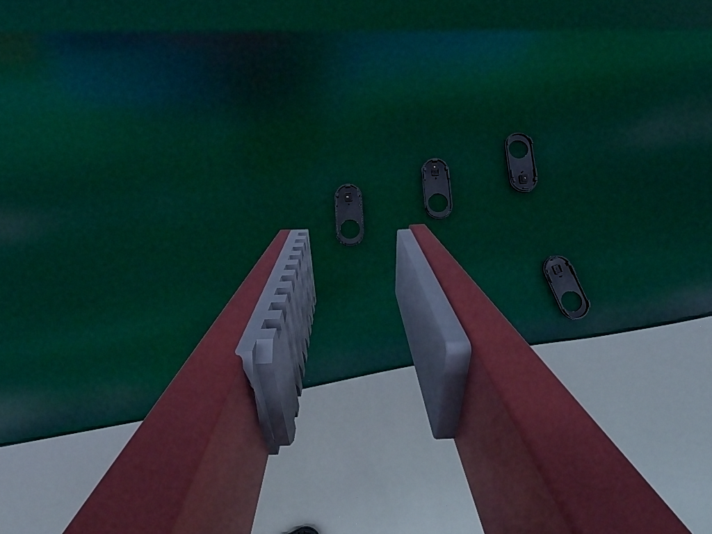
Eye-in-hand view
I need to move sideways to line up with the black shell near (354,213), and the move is 2 mm to the right.
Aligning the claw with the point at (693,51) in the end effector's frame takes 191 mm to the right and 63 mm up.
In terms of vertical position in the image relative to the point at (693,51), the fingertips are further down.
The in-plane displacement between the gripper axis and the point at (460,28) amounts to 63 mm to the right and 74 mm up.
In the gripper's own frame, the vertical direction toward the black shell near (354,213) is down.
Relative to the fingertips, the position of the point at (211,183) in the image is higher.
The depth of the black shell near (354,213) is 155 mm.
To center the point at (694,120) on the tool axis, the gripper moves 185 mm to the right and 29 mm up.
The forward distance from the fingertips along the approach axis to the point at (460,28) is 144 mm.
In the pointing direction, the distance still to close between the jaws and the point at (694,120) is 108 mm.
